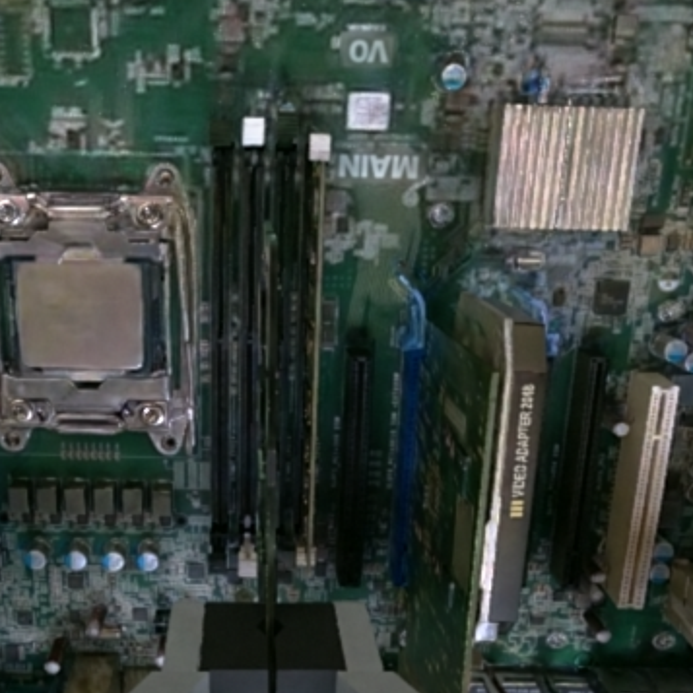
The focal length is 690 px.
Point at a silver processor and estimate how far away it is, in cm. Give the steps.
Position in the image: (80, 307)
Opposite edges: (7, 318), (164, 314)
Size in pixels = √((164 - 7)² + (318 - 314)²) = 157 px
True size ≈ 5.4 cm
Distance = focal length × true size / size in pixels = 690 × 5.4 / 157 = 23.7 cm
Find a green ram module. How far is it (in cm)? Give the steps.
Position in the image: (309, 416)
Opposite edges: (305, 562), (318, 159)
Size in pixels = √((318 - 305)² + (562 - 159)²) = 403 px
True size ≈ 13.2 cm
Distance = focal length × true size / size in pixels = 690 × 13.2 / 403 = 22.6 cm
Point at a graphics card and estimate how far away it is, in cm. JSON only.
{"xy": [499, 379], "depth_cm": 17.8}
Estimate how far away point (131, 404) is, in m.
0.244
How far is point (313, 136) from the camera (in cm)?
20.9
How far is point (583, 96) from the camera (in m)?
0.222
